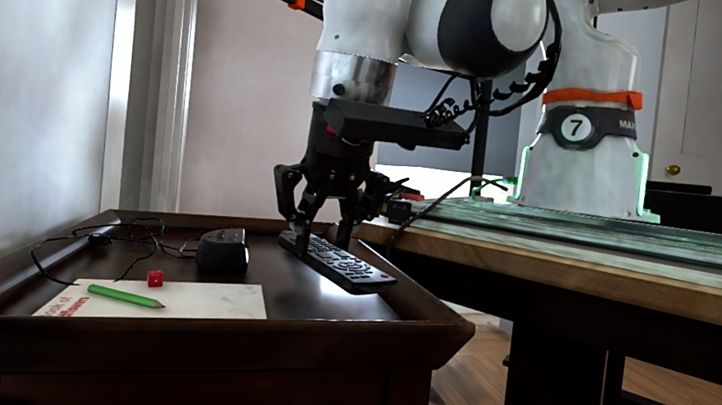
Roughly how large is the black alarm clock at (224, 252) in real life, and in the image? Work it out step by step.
Physical size ≈ 7.4 cm
Endpoints: (195, 252), (248, 252)
Size in the image = 248 − 195 = 53 px
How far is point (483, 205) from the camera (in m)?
0.801
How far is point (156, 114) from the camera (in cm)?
166.1
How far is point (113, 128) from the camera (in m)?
0.830
